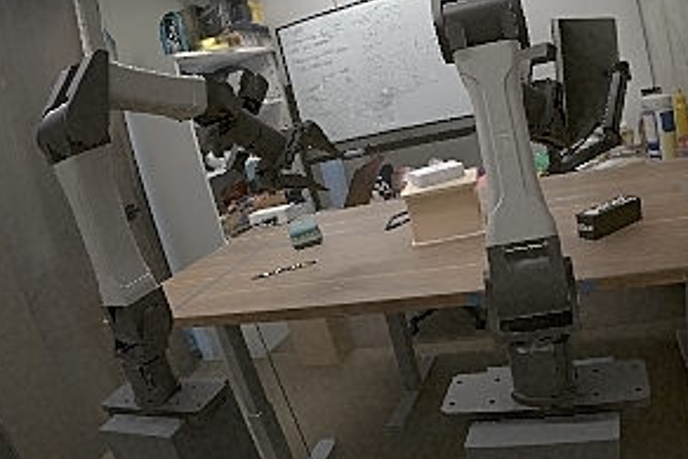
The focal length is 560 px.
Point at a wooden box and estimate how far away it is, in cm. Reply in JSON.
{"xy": [432, 227], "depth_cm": 108.1}
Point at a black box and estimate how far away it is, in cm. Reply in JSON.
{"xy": [623, 210], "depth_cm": 91.3}
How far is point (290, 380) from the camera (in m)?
2.58
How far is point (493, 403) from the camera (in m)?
0.51
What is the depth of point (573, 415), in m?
0.48
